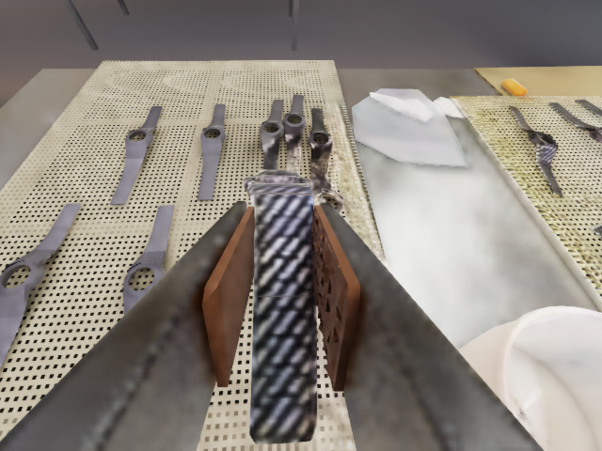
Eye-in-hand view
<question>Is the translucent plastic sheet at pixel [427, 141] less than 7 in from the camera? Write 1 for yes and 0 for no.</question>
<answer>0</answer>
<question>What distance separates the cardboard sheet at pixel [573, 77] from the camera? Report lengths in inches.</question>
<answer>20.9</answer>
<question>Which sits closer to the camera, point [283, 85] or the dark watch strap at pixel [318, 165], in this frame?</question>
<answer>dark watch strap at pixel [318, 165]</answer>
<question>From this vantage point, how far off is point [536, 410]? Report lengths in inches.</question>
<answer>8.1</answer>
